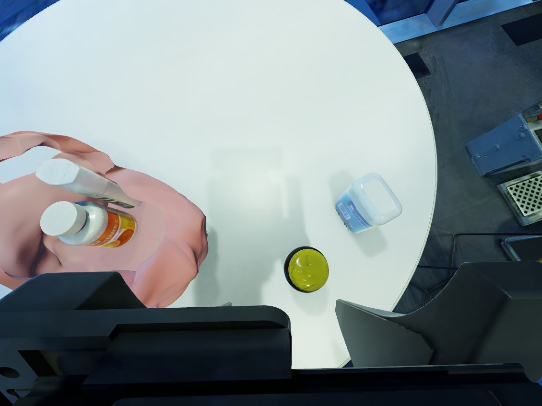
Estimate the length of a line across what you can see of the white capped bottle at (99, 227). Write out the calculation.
Physical size ≈ 5.3 cm
Opposite edges: (93, 246), (106, 206)
Size in pixels = √((106 - 93)² + (246 - 206)²) = 42 px
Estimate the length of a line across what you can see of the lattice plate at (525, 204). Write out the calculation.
Physical size ≈ 20.9 cm
Opposite edges: (530, 179), (541, 210)
Size in pixels = √((541 - 530)² + (210 - 179)²) = 33 px
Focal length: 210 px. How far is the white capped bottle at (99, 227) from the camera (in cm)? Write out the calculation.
Distance from the camera = focal length · physical size / size in pixels = 210 · 5.3 / 42 = 26.5 cm
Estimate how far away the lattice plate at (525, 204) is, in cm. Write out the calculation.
Distance from the camera = focal length · physical size / size in pixels = 210 · 20.9 / 33 = 133.0 cm
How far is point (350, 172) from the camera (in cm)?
35.4
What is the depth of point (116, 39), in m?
0.44
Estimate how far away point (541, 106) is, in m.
1.10
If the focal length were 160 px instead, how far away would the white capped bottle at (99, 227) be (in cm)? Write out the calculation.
Distance from the camera = focal length · physical size / size in pixels = 160 · 5.3 / 42 = 20.2 cm
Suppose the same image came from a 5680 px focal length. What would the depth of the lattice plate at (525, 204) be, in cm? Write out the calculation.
Distance from the camera = focal length · physical size / size in pixels = 5680 · 20.9 / 33 = 3597.3 cm
